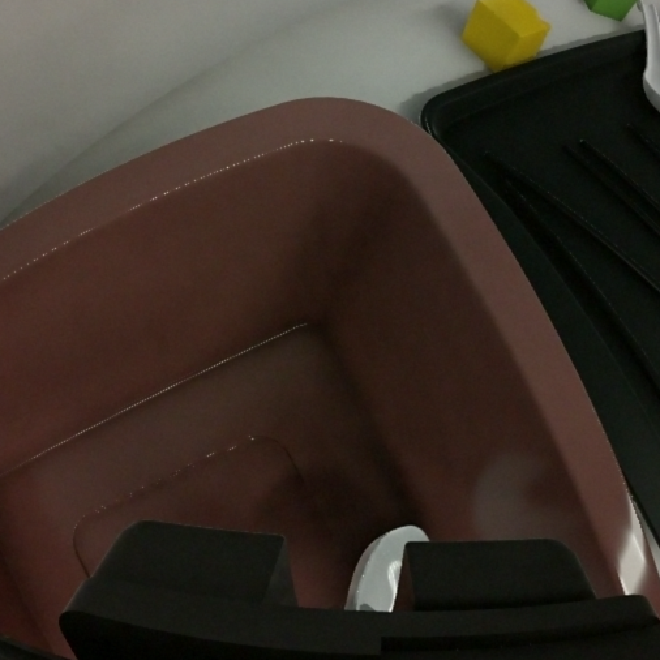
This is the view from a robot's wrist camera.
Operator: Ignoring left-right and up-down, how far ahead of the fingers along the approach axis is the yellow cube @ (492, 17)?
Robot: Approx. 14.1 cm.
Operator: Ignoring left-right and up-down, how far ahead of the fingers along the approach axis is the white spoon @ (659, 84)?
Robot: Approx. 19.5 cm.
Operator: From the jaws, how far left or right is the white spoon @ (659, 84)?
Robot: 21.1 cm right.
Operator: Compared with the jaws, is the yellow cube @ (492, 17) on the left or the right?
Robot: Right.
